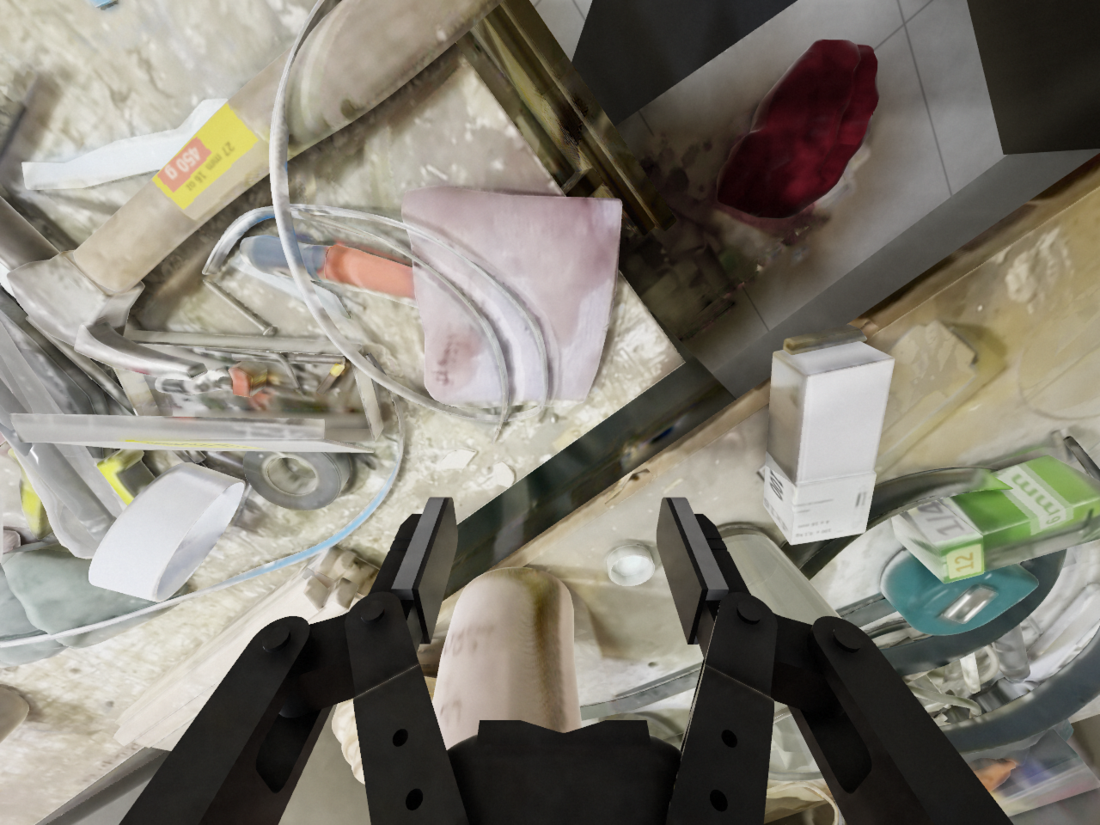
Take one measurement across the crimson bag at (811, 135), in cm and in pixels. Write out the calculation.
Real span ≈ 21.6 cm
Opposite edges: (760, 102), (849, 160)
Apparent span = √((849 − 760)² + (160 − 102)²) = 106 px
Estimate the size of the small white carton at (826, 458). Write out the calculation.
Real span ≈ 11.1 cm
Opposite edges: (821, 540), (835, 327)
Apparent span = √((835 − 821)² + (540 − 327)²) = 213 px
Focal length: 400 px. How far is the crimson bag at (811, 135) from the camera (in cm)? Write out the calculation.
Distance = focal length × real span / apparent span = 400 × 21.6 / 106 = 81.5 cm
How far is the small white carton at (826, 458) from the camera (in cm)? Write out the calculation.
Distance = focal length × real span / apparent span = 400 × 11.1 / 213 = 20.8 cm
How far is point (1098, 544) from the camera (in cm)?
27.7
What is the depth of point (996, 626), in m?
0.273
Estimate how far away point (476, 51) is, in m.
0.478
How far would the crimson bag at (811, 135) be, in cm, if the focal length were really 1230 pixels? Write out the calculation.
Distance = focal length × real span / apparent span = 1230 × 21.6 / 106 = 250.6 cm
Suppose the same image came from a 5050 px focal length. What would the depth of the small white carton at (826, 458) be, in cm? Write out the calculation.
Distance = focal length × real span / apparent span = 5050 × 11.1 / 213 = 263.2 cm
